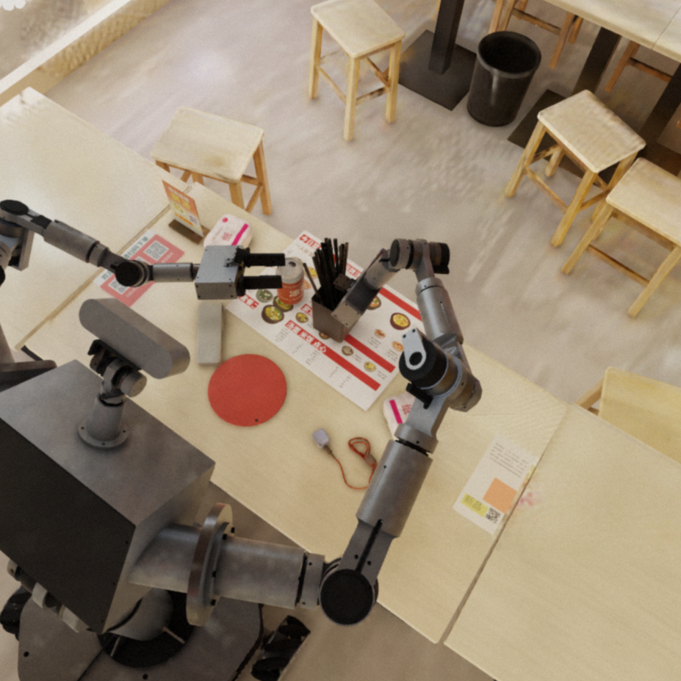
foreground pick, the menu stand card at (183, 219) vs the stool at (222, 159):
menu stand card
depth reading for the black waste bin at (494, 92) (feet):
9.0
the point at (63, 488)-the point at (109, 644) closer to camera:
point at (63, 488)
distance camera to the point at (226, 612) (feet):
5.5
